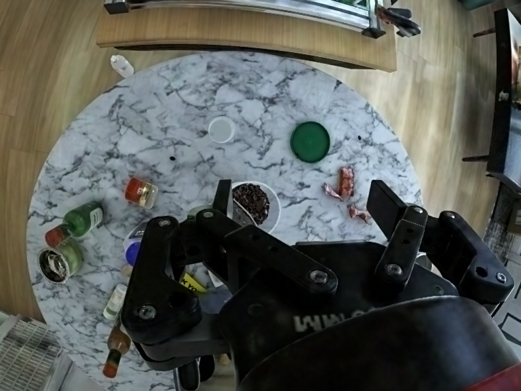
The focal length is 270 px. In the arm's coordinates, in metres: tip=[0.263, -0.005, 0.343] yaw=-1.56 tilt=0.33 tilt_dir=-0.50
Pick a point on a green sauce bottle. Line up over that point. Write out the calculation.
Green sauce bottle: pixel (82, 222)
Where the gripper would land: (236, 159)
Gap right in the image ≈ -0.274 m
Gap up in the image ≈ -0.085 m
Image right, in the arm's axes = (cos(yaw), sin(yaw)) = (cos(-1.56), sin(-1.56)) = (0.011, -1.000)
Image up, in the arm's axes = (-sin(yaw), cos(yaw)) = (1.000, 0.011)
Move = gap right · image right + gap up · image up = -0.274 · (0.011, -1.000) + (-0.085) · (1.000, 0.011) = (-0.088, 0.273) m
Target = tip + move = (0.263, -0.005) + (-0.088, 0.273) = (0.175, 0.268) m
Length of the move = √((-0.088)² + 0.273²) = 0.287 m
Already lined up (within 0.02 m)? 0.287 ≥ 0.02, so no
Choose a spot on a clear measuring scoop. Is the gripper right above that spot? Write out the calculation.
Clear measuring scoop: pixel (223, 127)
Where the gripper would land: (236, 159)
Gap right in the image ≈ -0.024 m
Gap up in the image ≈ 0.061 m
Image right, in the arm's axes = (cos(yaw), sin(yaw)) = (cos(-1.56), sin(-1.56)) = (0.011, -1.000)
Image up, in the arm's axes = (-sin(yaw), cos(yaw)) = (1.000, 0.011)
Move = gap right · image right + gap up · image up = -0.024 · (0.011, -1.000) + 0.061 · (1.000, 0.011) = (0.061, 0.025) m
Target = tip + move = (0.263, -0.005) + (0.061, 0.025) = (0.324, 0.020) m
Length of the move = √(0.061² + 0.025²) = 0.066 m
Lined up (within 0.02 m)? 0.066 ≥ 0.02, so no
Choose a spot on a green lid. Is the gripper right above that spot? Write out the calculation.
Green lid: pixel (310, 132)
Where the gripper would land: (236, 159)
Gap right in the image ≈ 0.151 m
Gap up in the image ≈ 0.052 m
Image right, in the arm's axes = (cos(yaw), sin(yaw)) = (cos(-1.56), sin(-1.56)) = (0.011, -1.000)
Image up, in the arm's axes = (-sin(yaw), cos(yaw)) = (1.000, 0.011)
Move = gap right · image right + gap up · image up = 0.151 · (0.011, -1.000) + 0.052 · (1.000, 0.011) = (0.054, -0.150) m
Target = tip + move = (0.263, -0.005) + (0.054, -0.150) = (0.317, -0.155) m
Length of the move = √(0.054² + (-0.150)²) = 0.159 m
Lined up (within 0.02 m)? 0.159 ≥ 0.02, so no
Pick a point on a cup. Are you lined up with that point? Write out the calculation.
Cup: pixel (273, 199)
Where the gripper would land: (236, 159)
Gap right in the image ≈ 0.047 m
Gap up in the image ≈ -0.063 m
Image right, in the arm's axes = (cos(yaw), sin(yaw)) = (cos(-1.56), sin(-1.56)) = (0.011, -1.000)
Image up, in the arm's axes = (-sin(yaw), cos(yaw)) = (1.000, 0.011)
Move = gap right · image right + gap up · image up = 0.047 · (0.011, -1.000) + (-0.063) · (1.000, 0.011) = (-0.062, -0.048) m
Target = tip + move = (0.263, -0.005) + (-0.062, -0.048) = (0.201, -0.053) m
Length of the move = √((-0.062)² + (-0.048)²) = 0.078 m
Lined up (within 0.02 m)? 0.078 ≥ 0.02, so no
